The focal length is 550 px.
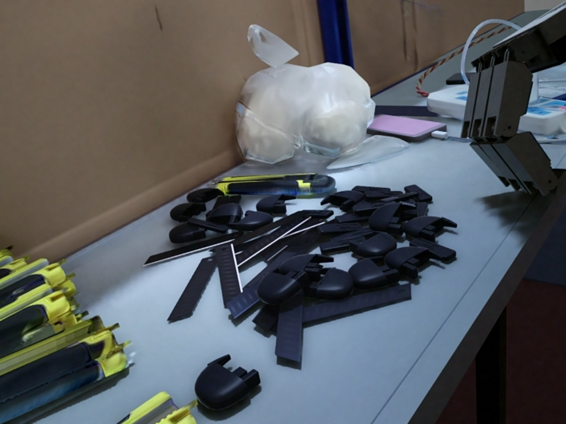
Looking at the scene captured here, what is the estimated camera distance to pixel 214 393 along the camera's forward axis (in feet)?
1.078

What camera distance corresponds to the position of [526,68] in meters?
0.447

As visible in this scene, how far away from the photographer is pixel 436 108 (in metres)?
0.835

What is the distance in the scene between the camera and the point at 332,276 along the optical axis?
16.81 inches

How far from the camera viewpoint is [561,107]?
0.659m

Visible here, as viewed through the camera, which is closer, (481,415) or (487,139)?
(487,139)

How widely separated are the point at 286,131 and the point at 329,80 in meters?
0.084

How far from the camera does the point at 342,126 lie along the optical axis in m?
0.678

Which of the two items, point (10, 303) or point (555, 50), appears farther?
point (555, 50)

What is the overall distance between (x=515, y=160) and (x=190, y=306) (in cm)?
29.2

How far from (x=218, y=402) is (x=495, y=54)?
36.5 cm

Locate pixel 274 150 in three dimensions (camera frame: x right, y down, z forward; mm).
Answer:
(-11, -79, 718)

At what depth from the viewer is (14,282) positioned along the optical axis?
0.441 metres

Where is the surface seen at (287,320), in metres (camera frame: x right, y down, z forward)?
(0.003, 0.077, 0.394)

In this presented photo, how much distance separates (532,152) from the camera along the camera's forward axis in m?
0.454

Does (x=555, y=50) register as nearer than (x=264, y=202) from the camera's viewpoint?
Yes

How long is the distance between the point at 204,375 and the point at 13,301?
0.526 feet
